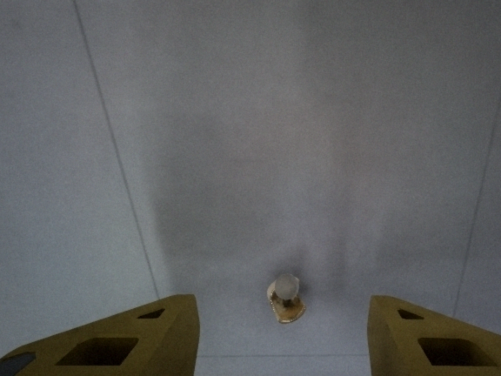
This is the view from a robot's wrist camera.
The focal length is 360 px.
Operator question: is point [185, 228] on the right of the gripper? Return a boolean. false
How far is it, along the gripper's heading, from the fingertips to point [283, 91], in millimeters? about 16 mm
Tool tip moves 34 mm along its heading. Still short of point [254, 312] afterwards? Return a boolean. false
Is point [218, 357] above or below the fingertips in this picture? below
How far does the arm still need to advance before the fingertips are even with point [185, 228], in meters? about 0.016 m
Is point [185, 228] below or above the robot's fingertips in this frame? above
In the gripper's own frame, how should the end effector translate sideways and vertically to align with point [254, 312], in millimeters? left 10 mm and down 19 mm
